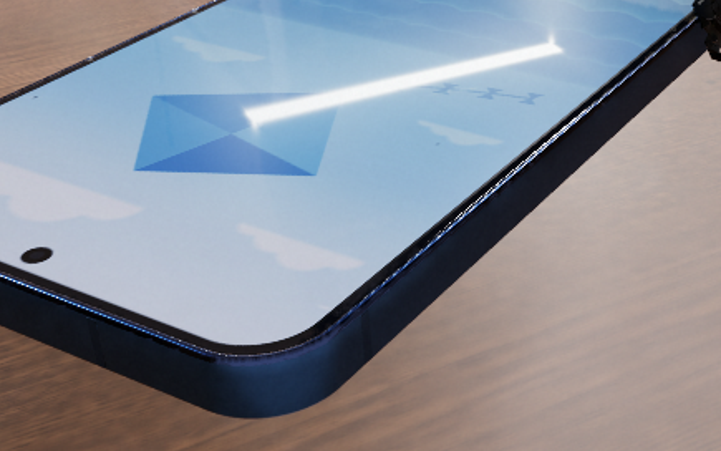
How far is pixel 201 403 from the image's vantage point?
125 millimetres

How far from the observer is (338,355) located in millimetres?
124

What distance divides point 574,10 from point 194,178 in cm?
7.5

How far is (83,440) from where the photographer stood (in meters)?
0.26

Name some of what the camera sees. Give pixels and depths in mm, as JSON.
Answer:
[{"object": "phone", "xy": [150, 216], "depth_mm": 145}]

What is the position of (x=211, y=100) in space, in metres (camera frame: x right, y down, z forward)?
(-0.021, -0.017, 0.173)

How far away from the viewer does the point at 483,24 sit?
0.19m

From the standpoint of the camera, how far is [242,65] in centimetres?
18.3

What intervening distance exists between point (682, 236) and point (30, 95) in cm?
18.4

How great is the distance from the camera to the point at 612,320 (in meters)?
0.28

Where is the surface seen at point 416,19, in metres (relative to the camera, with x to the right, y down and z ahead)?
(0.009, -0.033, 0.195)

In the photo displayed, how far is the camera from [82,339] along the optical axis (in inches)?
5.20

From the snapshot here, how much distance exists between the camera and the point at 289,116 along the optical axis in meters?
0.17
